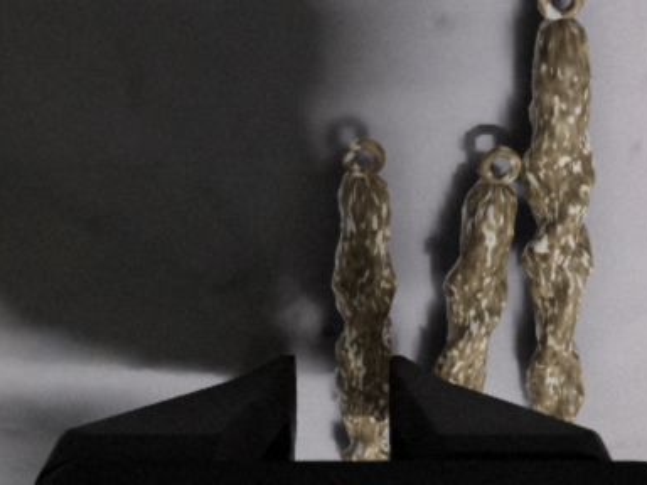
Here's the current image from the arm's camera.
More than 10cm between the camera and the gold twisted ornament at pixel (x=371, y=303)?
yes
Which is at a greater distance from the camera, the surface at (x=209, y=484) or the surface at (x=543, y=106)?
the surface at (x=543, y=106)
How far into the scene is the surface at (x=351, y=255), counting from the camera? Round it.
approx. 15cm
Which object has the greater depth, the surface at (x=572, y=403) or the surface at (x=504, y=223)?
the surface at (x=572, y=403)
What's the depth to the surface at (x=501, y=469)? Round it.
approx. 9cm
Distance of the gold twisted ornament at pixel (x=371, y=303) relative to the surface at (x=543, y=106)? Round it.
approx. 5cm
How far away from the viewer does the surface at (x=358, y=312) sit? Round it.
approx. 16cm
